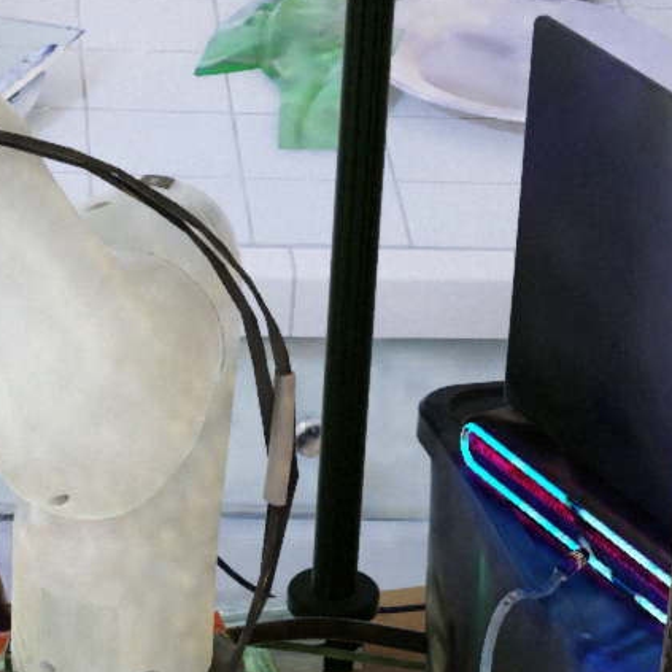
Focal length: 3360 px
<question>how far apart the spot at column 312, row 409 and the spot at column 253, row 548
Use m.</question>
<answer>Approx. 0.12 m.</answer>
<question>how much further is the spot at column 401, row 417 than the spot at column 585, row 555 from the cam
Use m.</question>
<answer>Approx. 0.50 m.</answer>
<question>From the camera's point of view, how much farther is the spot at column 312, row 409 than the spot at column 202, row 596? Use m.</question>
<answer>Approx. 0.60 m.</answer>
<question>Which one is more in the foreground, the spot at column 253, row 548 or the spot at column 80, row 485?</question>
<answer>The spot at column 80, row 485.</answer>
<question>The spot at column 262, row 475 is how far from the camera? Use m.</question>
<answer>Approx. 2.40 m.</answer>
